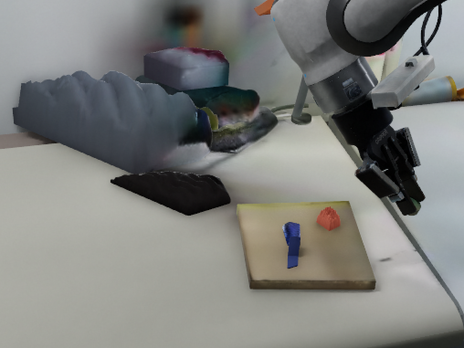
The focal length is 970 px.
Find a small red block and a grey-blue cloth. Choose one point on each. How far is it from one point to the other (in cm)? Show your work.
Small red block: at (332, 221), depth ≈ 146.6 cm
Grey-blue cloth: at (167, 136), depth ≈ 160.2 cm
Gap in the image plane ≈ 29.1 cm
Depth gap = 160.2 − 146.6 = 13.6 cm
Distance = √(gap in the image plane² + depth gap²) = √(29.1² + 13.6²) = 32.1 cm
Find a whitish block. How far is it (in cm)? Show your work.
Pixel: (184, 75)
Edge pixels: (144, 68), (229, 68)
Size in pixels = 229 − 144 = 85 px
Actual size ≈ 15.0 cm
Depth = focal length × actual size / size in pixels = 970 × 15.0 / 85 = 171.2 cm
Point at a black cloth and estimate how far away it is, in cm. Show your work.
Pixel: (197, 196)
Edge pixels: (124, 188), (230, 197)
Size in pixels = √((230 − 124)² + (197 − 188)²) = 106 px
Actual size ≈ 17.3 cm
Depth = focal length × actual size / size in pixels = 970 × 17.3 / 106 = 158.3 cm
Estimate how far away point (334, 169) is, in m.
1.65
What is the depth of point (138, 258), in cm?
142.2
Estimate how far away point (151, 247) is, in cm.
144.5
